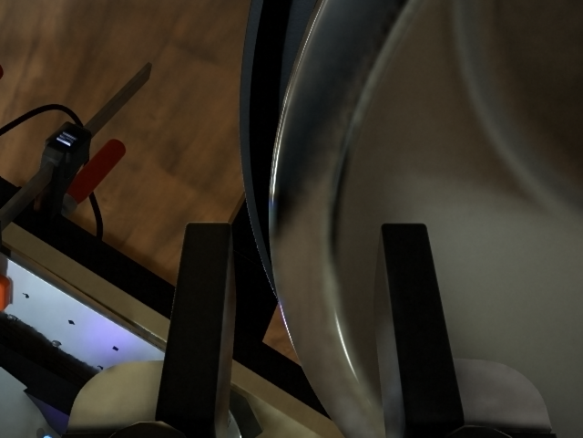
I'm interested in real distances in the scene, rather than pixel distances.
distance from pixel (419, 308) to pixel (424, 146) is roughly 10.9 centimeters
With pixel (419, 308) set to zero depth, pixel (424, 146) sits at 10.1 centimeters.
Pixel (569, 180) and pixel (111, 229) sit about 161.0 centimeters from each other.
Pixel (478, 38) has a depth from the camera of 24.1 centimeters.
The camera is separated from pixel (175, 41) by 132.7 centimeters.
The image puts pixel (111, 229) at a depth of 177.0 centimeters.
